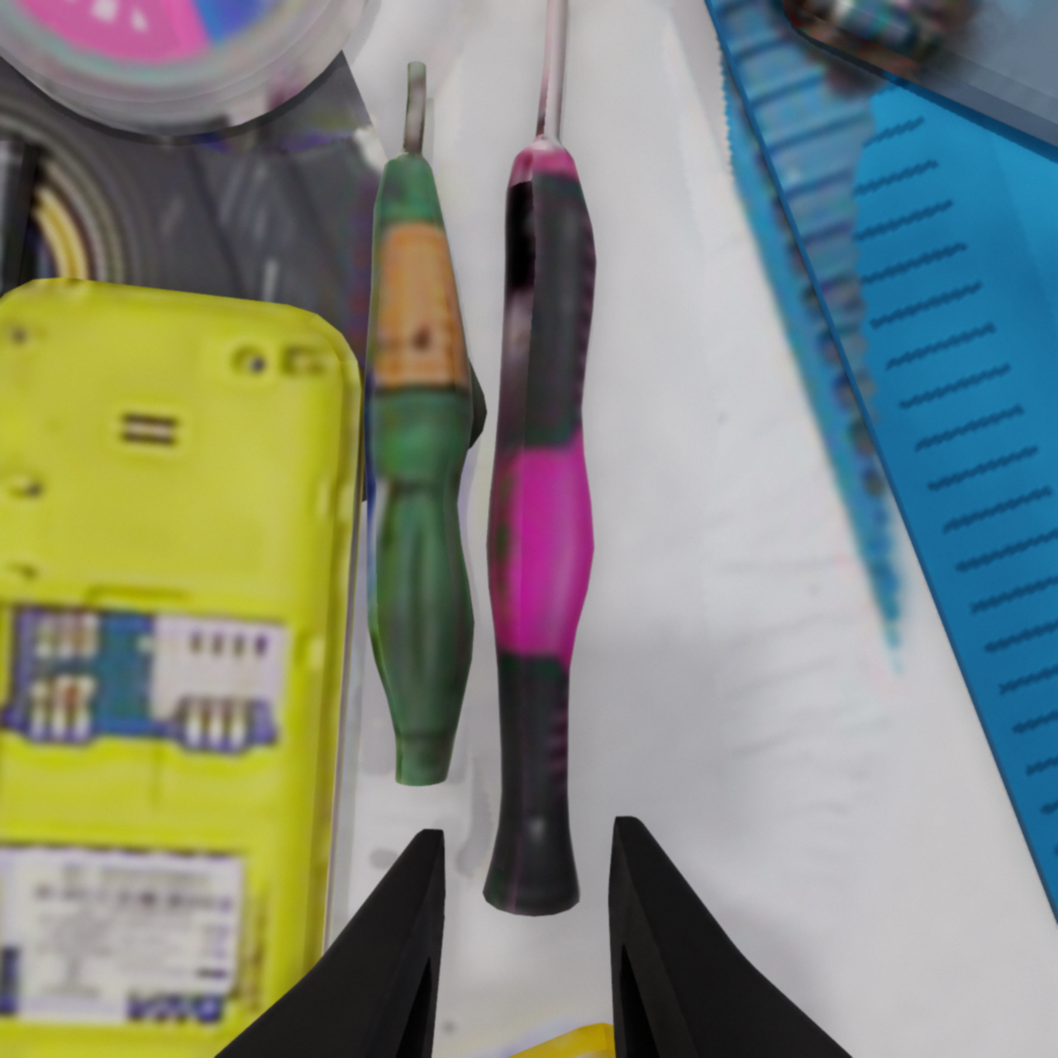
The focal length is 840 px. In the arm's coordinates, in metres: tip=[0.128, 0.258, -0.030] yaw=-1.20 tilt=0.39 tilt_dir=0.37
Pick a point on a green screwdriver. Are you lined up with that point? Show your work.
Green screwdriver: pixel (411, 510)
Spot straight below the gripper: (528, 831)
Error right in the image ≈ -0.015 m
Error up in the image ≈ 0.046 m
Image right, in the arm's axes = (cos(yaw), sin(yaw)) = (cos(-1.20), sin(-1.20)) = (0.362, -0.932)
Image up, in the arm's axes = (-sin(yaw), cos(yaw)) = (0.932, 0.362)
Move = error right × image right + error up × image up = -0.015 × (0.362, -0.932) + 0.046 × (0.932, 0.362) = (0.037, 0.031) m
Target = tip + move = (0.128, 0.258) + (0.037, 0.031) = (0.165, 0.289) m
Length of the move = √(0.037² + 0.031²) = 0.048 m
Lined up (within 0.02 m)? 0.048 ≥ 0.02, so no
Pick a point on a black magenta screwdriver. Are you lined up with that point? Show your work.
Black magenta screwdriver: pixel (526, 502)
Spot straight below the gripper: (528, 831)
Error right in the image ≈ -0.001 m
Error up in the image ≈ 0.048 m
Image right, in the arm's axes = (cos(yaw), sin(yaw)) = (cos(-1.20), sin(-1.20)) = (0.362, -0.932)
Image up, in the arm's axes = (-sin(yaw), cos(yaw)) = (0.932, 0.362)
Move = error right × image right + error up × image up = -0.001 × (0.362, -0.932) + 0.048 × (0.932, 0.362) = (0.044, 0.018) m
Target = tip + move = (0.128, 0.258) + (0.044, 0.018) = (0.172, 0.276) m
Length of the move = √(0.044² + 0.018²) = 0.048 m
Lined up (within 0.02 m)? 0.048 ≥ 0.02, so no
